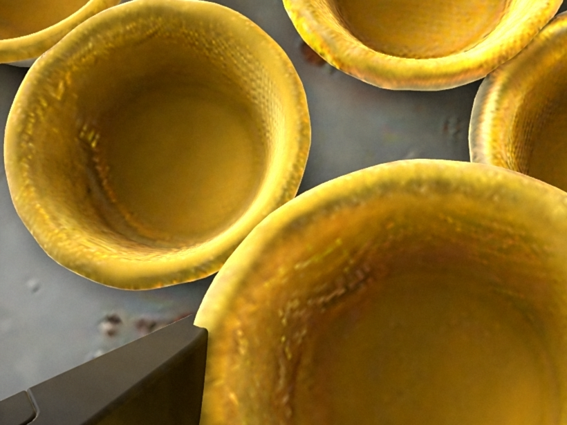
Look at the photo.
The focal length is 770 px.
Check the distance from my fingertips to the yellow tart shell at x=135, y=106. Roughly is fine. Tell me briefly.
I estimate 0.10 m.
